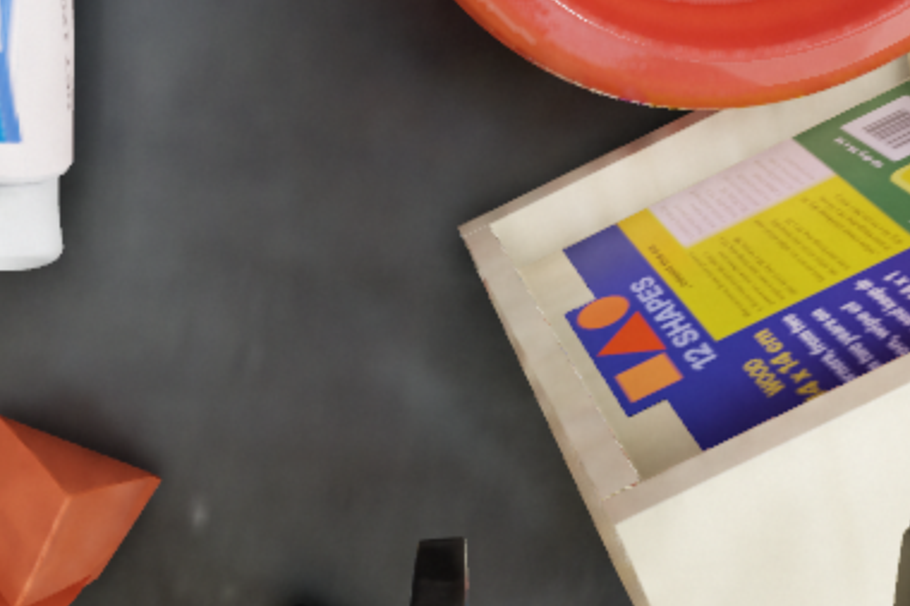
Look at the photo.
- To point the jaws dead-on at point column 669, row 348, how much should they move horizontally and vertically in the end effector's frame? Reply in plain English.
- It's 1.4 cm to the right and 1.2 cm up in the gripper's frame.
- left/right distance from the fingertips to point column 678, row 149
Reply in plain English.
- About 2.6 cm to the right, I think.
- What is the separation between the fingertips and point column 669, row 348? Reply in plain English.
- Around 9.0 cm to point column 669, row 348.
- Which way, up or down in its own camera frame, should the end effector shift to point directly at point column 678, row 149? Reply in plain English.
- Move up in the image.
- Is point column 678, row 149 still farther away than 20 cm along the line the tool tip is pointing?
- nope
